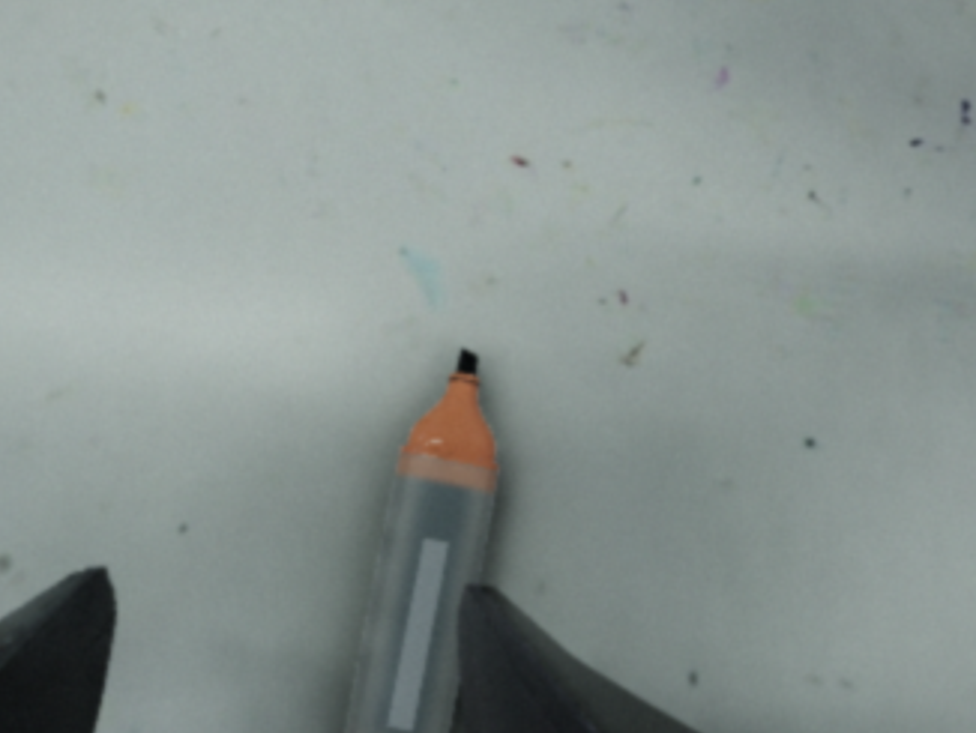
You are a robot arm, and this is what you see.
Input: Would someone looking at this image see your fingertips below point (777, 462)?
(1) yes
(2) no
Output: 1
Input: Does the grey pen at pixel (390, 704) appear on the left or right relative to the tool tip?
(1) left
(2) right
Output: 2
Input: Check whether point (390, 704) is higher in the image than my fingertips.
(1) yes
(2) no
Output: 2
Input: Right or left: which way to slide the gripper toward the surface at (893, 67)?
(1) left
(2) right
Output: 2
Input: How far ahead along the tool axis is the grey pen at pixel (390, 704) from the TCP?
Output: 0.9 centimeters
